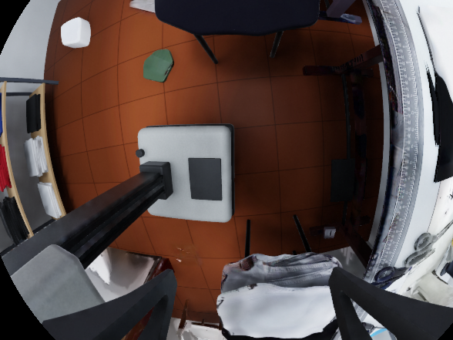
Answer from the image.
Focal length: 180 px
(1) Tell me the end-effector-frame translation to the scissors near (x=394, y=274). Report lengths in centimeters. Answer in JSON. Use signs: + is right and down and forward.
Solution: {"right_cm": 29.5, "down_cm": 19.8, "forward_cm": 10.4}
(2) how far is the large grey scissors near (x=426, y=246) off the gripper centerline, left or right? Report lengths in centimeters. Answer in JSON. Count right as positive.
Solution: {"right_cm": 37.7}
(3) How far must the jaws travel forward to reach the level of the large grey scissors near (x=426, y=246)? Report lengths in centimeters. Answer in JSON.
Solution: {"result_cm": 10.6}
(4) Relative move from jaws to the point at (x=434, y=106)? Report lengths in centimeters. Answer in JSON. Count right and down and forward as positive.
Solution: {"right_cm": 28.9, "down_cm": -12.5, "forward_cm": 11.4}
